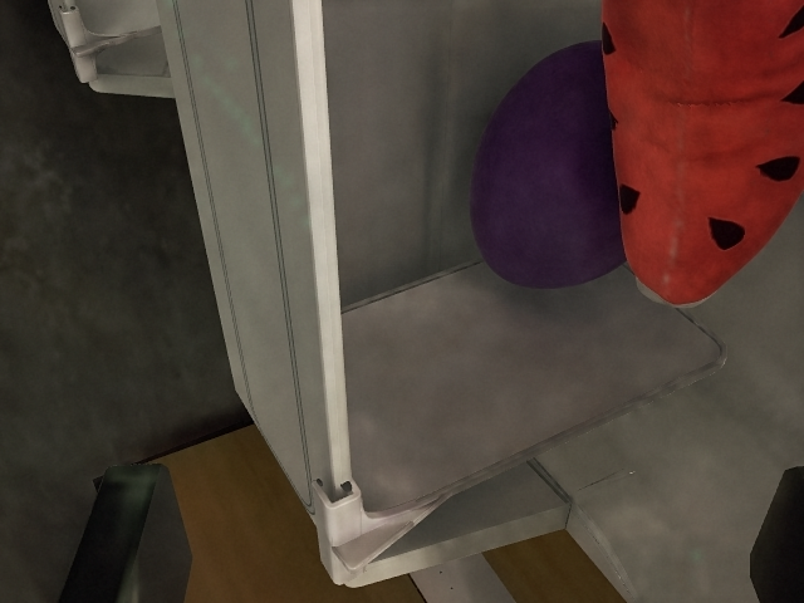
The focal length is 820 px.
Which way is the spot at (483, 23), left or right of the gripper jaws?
Right
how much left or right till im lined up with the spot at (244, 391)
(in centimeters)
6 centimeters left
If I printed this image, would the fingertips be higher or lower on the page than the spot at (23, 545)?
Higher
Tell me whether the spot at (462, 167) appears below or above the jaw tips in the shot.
Above
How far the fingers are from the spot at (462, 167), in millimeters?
Around 187 millimeters
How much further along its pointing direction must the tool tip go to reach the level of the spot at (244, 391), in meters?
Around 0.13 meters
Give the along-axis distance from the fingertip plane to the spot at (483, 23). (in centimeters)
Around 18 centimeters
